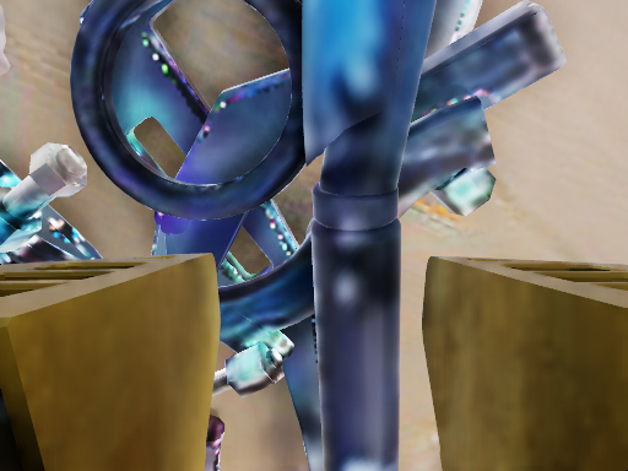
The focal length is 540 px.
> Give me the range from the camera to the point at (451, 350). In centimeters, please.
7 cm
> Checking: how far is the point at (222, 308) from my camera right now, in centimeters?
12 cm
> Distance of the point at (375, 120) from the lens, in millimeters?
83 mm
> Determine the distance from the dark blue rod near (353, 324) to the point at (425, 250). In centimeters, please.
5 cm
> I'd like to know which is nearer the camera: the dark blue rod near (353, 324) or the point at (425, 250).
The dark blue rod near (353, 324)
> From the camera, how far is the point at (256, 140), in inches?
4 in
